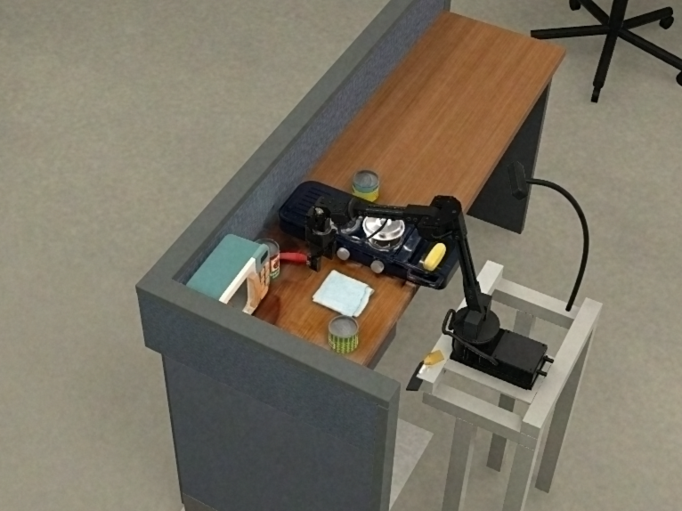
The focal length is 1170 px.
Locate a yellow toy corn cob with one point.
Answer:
[437, 255]

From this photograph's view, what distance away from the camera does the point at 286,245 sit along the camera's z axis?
274.5cm

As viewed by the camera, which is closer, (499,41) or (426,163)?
(426,163)

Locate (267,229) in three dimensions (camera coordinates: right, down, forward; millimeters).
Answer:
(-174, -62, 2781)

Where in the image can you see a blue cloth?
[332, 296]

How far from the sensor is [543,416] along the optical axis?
7.923ft

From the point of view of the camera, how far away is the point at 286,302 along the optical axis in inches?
103.18

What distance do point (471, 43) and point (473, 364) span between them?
118.3 cm

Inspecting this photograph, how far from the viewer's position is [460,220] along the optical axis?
2280mm

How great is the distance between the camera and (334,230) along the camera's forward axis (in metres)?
2.529

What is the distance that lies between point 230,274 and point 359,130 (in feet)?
2.412

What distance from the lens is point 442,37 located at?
3.334 metres

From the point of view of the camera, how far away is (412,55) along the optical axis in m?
3.272

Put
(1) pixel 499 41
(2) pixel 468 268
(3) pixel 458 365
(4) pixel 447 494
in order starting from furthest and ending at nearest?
(1) pixel 499 41 → (4) pixel 447 494 → (3) pixel 458 365 → (2) pixel 468 268

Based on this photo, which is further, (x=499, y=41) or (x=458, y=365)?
(x=499, y=41)

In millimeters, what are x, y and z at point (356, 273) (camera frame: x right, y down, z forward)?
(36, 42, 2687)

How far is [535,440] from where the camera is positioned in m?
2.426

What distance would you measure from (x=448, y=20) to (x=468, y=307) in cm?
124.3

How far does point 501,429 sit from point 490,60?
1.218 m
